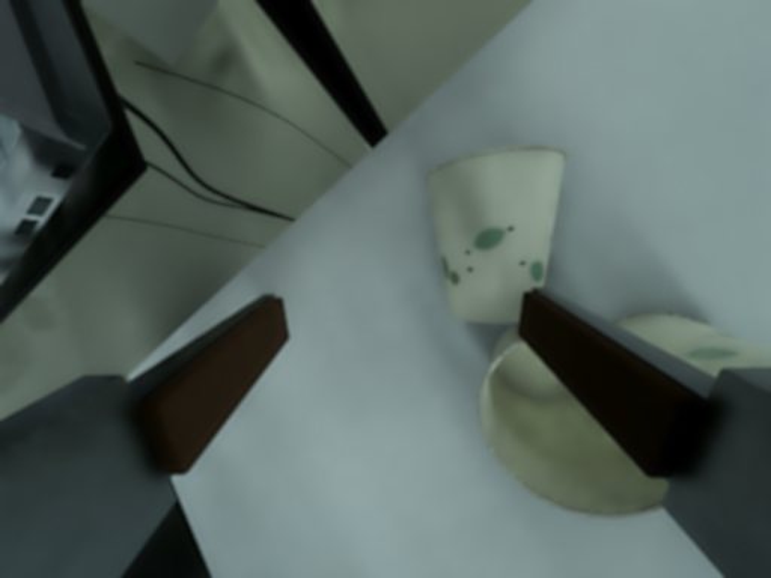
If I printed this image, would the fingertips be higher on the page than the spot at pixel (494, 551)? Yes
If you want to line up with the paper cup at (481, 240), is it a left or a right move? Right
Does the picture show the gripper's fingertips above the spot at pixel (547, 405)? Yes
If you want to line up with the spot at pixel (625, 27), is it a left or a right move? Right
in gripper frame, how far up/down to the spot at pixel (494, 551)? Down: 20.9 cm
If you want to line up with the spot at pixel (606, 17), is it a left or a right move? Right
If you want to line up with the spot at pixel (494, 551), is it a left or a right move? Right
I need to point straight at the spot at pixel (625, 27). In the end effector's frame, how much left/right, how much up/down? Right: 13.5 cm, up: 13.3 cm
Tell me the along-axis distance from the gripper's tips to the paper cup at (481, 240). 5.6 cm
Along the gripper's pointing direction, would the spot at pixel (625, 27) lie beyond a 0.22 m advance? No
